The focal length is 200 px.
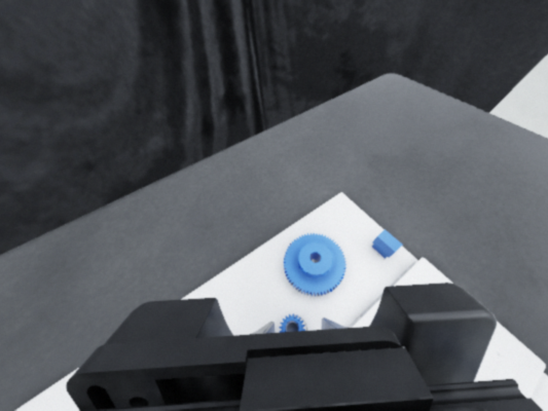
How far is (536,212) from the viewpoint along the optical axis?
8.44 inches

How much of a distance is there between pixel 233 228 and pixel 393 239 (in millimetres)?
173

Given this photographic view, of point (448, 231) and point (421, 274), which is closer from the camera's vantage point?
point (421, 274)

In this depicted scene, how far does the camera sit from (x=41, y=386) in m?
0.183

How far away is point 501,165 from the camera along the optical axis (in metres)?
0.257

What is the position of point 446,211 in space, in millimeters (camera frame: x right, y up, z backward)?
(216, -7, -228)

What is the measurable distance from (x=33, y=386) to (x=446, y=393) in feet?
0.954

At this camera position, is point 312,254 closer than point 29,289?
Yes

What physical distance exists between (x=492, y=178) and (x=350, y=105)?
25.0cm

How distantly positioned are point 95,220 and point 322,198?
283 millimetres

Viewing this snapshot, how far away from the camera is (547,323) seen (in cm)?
15.7

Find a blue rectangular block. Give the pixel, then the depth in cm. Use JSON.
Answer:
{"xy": [389, 248], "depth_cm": 18.1}

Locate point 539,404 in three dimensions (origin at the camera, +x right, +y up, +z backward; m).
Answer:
(0.197, -0.147, -0.129)

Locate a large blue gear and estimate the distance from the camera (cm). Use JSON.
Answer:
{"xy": [301, 274], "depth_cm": 19.1}

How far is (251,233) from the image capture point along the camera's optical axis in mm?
240

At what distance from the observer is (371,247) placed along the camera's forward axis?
0.208m

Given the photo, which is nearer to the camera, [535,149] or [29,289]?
[29,289]

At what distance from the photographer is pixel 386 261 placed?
198 millimetres

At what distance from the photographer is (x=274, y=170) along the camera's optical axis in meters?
0.293
